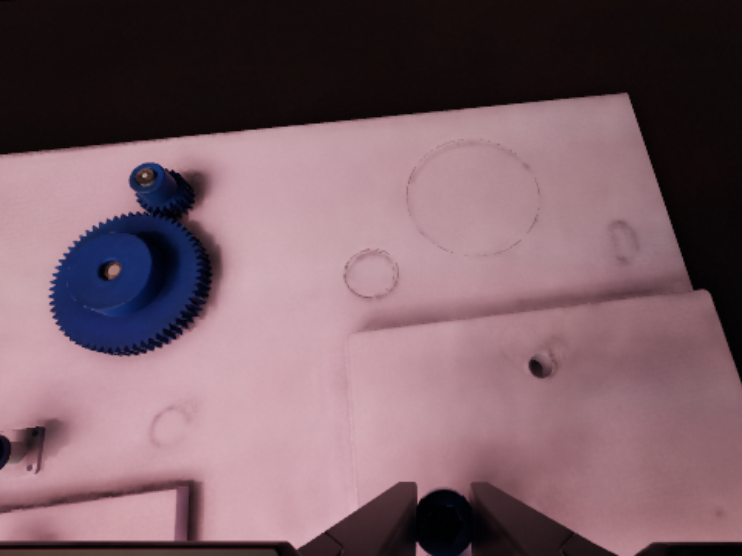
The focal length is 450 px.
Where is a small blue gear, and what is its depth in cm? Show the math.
Pixel: (169, 192)
Endpoints: (153, 212), (169, 171)
Apparent size = √((169 − 153)² + (212 − 171)²) = 44 px
Real size ≈ 2.0 cm
Distance = focal length × real size ÷ apparent size = 450 × 2.0 ÷ 44 = 20.5 cm
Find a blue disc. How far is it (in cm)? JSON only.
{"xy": [142, 243], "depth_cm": 18.2}
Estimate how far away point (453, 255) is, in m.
0.204
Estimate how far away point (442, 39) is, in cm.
25.3
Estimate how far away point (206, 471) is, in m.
0.173
